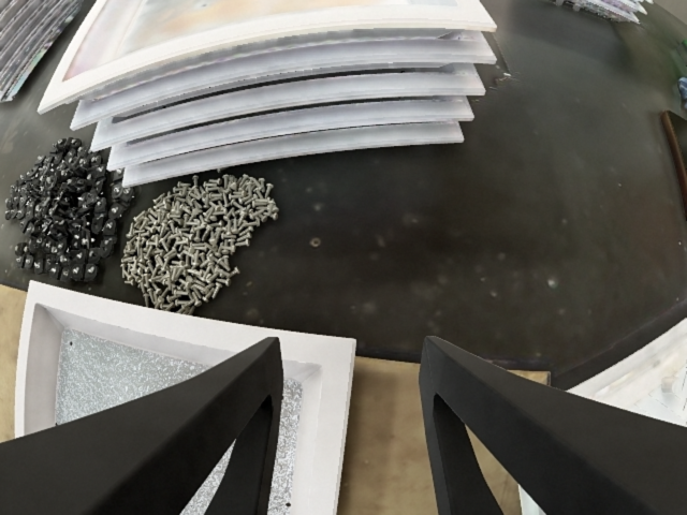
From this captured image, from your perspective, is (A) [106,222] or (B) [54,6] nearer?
(A) [106,222]

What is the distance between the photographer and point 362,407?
153mm

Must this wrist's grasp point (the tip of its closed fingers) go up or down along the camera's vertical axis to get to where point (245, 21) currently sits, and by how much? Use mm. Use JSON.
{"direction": "up", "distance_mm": 114}

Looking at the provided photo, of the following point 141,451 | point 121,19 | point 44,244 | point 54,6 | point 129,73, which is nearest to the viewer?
point 141,451

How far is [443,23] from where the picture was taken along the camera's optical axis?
102mm

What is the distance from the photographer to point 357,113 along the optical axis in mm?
156

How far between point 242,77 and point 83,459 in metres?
0.136

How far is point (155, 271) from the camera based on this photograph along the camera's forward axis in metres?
0.182

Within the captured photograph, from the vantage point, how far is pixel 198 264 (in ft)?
0.594

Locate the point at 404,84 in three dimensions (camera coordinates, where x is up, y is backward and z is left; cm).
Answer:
(7.8, -13.8, -2.7)

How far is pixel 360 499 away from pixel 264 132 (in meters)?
0.187

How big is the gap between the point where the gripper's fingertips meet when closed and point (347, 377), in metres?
0.056

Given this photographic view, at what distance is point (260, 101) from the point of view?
0.137m

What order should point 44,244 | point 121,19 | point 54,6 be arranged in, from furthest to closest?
1. point 54,6
2. point 44,244
3. point 121,19

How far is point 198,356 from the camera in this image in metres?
0.151

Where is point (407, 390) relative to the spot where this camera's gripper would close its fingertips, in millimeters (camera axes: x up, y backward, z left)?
(-39, -73, -29)

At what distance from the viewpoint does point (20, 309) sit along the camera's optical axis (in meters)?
0.171

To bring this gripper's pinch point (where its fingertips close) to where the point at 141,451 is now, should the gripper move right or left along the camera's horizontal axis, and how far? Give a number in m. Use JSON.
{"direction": "left", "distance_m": 0.021}

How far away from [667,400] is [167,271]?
0.923 feet

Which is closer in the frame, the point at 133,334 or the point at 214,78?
the point at 214,78

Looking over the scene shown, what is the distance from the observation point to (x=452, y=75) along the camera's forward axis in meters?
0.139

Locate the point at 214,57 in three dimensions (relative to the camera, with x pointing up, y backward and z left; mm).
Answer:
(85, -120, 55)

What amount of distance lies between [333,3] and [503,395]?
172mm

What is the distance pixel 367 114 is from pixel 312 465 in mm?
160

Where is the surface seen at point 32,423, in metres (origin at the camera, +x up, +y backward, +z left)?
(-0.101, -0.128, 0.190)

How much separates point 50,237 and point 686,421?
0.420 metres

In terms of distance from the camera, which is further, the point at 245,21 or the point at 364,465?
the point at 364,465
